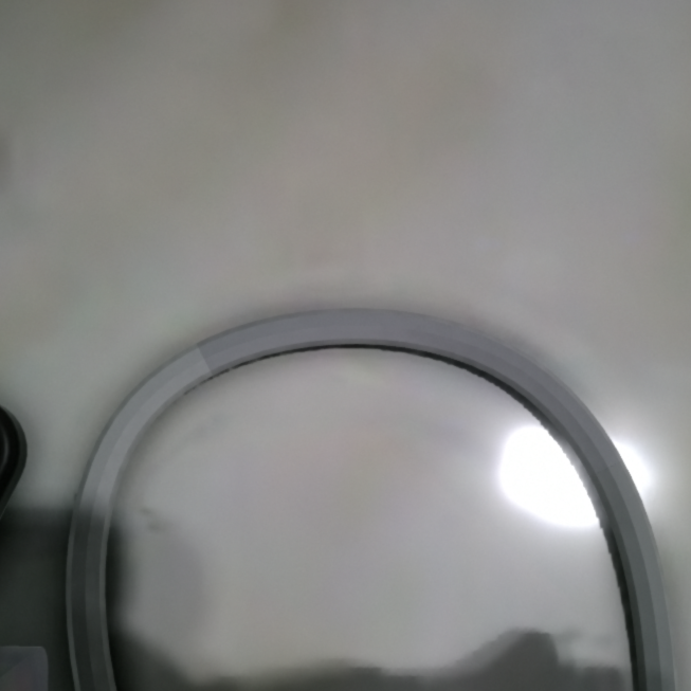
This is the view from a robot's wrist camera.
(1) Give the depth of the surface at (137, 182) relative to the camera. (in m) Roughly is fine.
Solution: 0.19 meters.
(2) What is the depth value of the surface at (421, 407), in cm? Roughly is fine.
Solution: 18 centimeters.
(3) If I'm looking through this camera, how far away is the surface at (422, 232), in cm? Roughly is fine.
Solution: 19 centimeters.
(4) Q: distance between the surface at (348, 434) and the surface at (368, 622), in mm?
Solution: 33 millimeters.
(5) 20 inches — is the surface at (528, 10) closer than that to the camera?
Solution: Yes.
